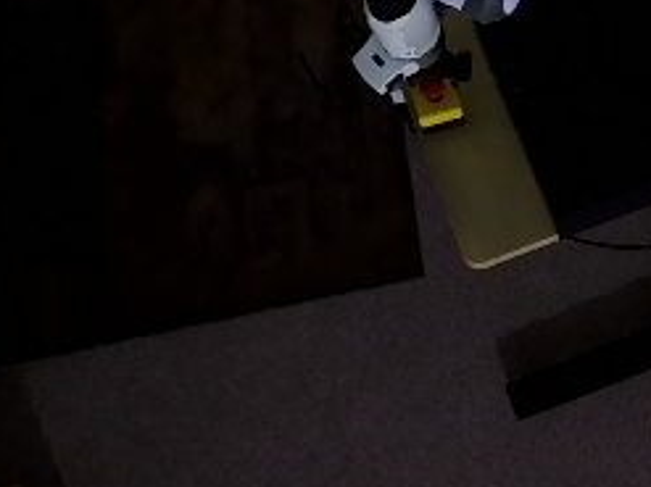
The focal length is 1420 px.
Range to the point at (594, 88)? Tell me briefly. -> 2.04 m, roughly.
What's the as-the-crow-flies distance from the point at (533, 67) to the point at (633, 190)? Tell me briefly. -> Estimated: 0.24 m.
Depth to the point at (589, 222), please. Answer in a sentence. -> The depth is 2.05 m.
How much distance separates the camera from the point at (533, 67)? Tell me briefly. -> 2.08 m or so.
